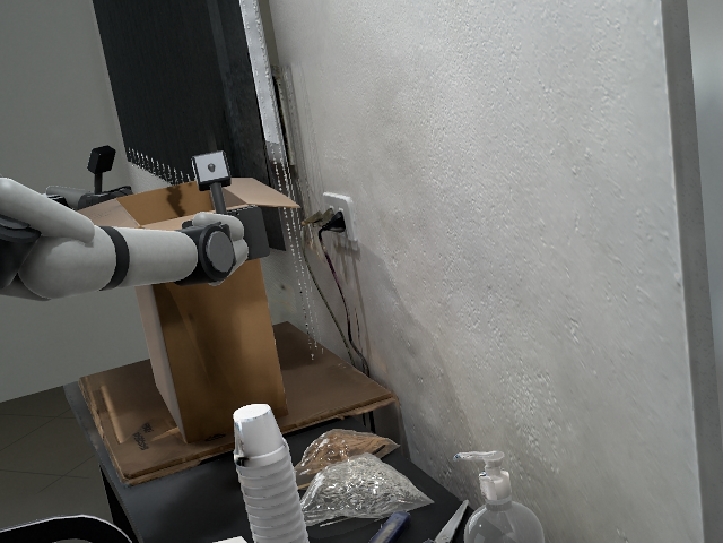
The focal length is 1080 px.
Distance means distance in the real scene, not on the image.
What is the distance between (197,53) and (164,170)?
0.645 metres

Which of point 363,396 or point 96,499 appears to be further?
point 96,499

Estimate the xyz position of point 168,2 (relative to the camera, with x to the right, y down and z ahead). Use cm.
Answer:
(-38.8, -54.0, 216.4)

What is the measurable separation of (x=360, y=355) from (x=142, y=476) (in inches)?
15.56

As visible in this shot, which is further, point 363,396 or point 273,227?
point 273,227

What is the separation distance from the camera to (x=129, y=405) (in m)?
1.744

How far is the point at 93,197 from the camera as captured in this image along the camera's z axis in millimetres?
1818

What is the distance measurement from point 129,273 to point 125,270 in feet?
0.036

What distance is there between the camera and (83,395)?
187.7 centimetres

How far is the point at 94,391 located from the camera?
72.40 inches

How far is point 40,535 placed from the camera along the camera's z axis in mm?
708

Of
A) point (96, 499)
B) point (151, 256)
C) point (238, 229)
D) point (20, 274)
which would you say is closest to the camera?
point (20, 274)

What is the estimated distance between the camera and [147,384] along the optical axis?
1834mm

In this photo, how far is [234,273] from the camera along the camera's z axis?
152.2cm

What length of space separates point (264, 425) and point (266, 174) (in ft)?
2.812

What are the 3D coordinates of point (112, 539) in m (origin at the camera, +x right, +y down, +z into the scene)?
(-0.169, 0.181, 0.728)

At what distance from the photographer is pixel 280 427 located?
1550 mm
